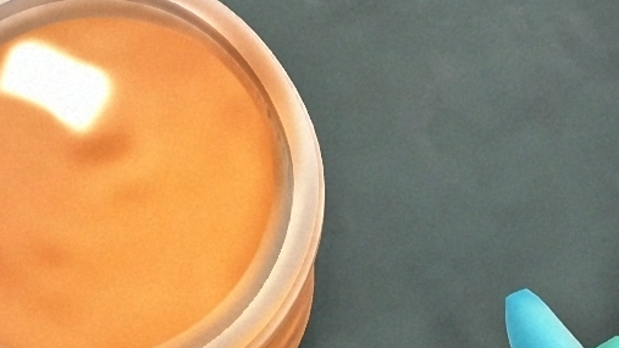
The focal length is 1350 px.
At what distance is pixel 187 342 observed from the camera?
0.847 feet

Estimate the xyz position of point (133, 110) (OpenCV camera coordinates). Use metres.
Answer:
(-0.036, -0.013, 0.274)

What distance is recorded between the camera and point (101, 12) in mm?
281

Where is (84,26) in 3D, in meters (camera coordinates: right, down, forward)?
(-0.047, -0.031, 0.280)

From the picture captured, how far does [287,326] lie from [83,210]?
0.162ft

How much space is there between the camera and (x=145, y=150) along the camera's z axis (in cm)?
27.1

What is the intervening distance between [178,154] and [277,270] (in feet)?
0.11

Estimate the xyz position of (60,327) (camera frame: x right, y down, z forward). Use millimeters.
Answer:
(-48, 29, 260)

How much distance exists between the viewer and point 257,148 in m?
0.27

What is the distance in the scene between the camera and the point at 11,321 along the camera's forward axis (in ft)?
0.85

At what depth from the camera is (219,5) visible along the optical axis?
0.28m

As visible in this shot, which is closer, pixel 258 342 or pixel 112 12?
pixel 258 342

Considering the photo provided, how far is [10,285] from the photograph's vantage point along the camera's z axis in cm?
26.3

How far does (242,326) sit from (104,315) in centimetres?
2.7

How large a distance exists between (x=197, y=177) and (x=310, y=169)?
0.076 ft

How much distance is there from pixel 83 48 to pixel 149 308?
2.24 inches

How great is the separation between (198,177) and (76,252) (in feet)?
0.09

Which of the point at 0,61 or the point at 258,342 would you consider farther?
the point at 0,61

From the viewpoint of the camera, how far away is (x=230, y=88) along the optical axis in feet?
0.90

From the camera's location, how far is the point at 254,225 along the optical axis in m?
0.27
